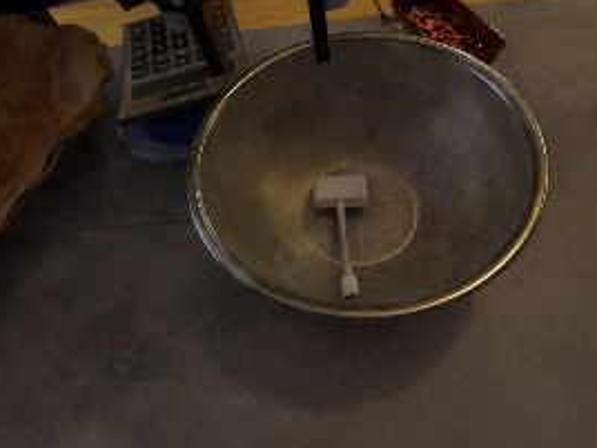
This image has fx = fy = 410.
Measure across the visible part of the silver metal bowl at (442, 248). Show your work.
Real span ≈ 19.3 cm
Edge pixels: (187, 177), (549, 177)
Apparent span = 549 - 187 = 362 px
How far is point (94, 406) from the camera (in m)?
0.25
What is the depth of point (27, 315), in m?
0.28
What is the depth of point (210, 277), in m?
0.28
